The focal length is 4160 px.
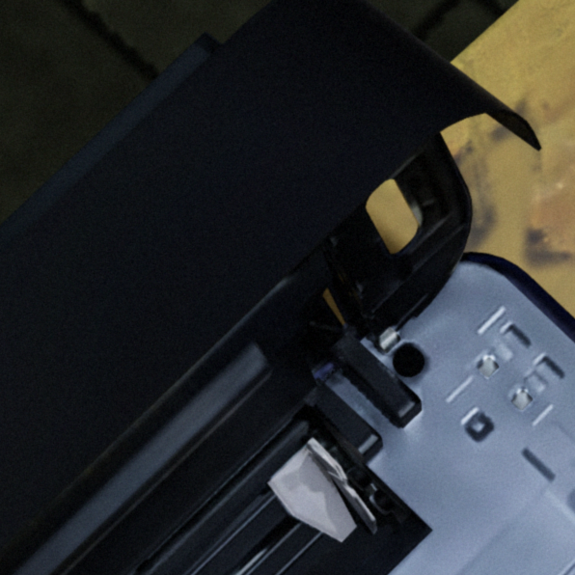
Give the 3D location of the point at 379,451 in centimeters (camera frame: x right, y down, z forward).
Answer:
(4.3, 7.7, 196.5)

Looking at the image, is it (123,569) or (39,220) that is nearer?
(39,220)

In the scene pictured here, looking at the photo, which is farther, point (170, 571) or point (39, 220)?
point (170, 571)

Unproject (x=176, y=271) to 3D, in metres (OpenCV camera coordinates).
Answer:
(-0.046, -0.007, 1.720)

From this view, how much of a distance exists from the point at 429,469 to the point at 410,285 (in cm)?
8.7

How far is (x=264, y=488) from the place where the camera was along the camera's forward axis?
1.962 metres

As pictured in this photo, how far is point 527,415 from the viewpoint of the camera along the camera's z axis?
6.453ft

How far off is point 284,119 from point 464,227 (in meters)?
0.240

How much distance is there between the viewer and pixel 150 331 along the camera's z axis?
1709 millimetres

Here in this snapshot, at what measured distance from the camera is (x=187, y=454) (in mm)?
1899

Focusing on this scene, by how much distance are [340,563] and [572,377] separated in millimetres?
145

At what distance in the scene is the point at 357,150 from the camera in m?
1.724

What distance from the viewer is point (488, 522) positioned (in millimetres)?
1954

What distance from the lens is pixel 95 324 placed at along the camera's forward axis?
1.719 metres

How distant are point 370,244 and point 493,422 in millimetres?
111

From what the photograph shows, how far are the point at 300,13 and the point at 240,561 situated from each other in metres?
0.317

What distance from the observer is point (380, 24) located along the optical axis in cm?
177.6

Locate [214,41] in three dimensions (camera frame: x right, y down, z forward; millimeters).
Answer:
(-31, -105, 1777)

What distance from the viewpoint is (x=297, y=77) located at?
1752 mm

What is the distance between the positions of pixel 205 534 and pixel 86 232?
0.255 m

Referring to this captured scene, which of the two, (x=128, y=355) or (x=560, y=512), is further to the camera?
(x=560, y=512)
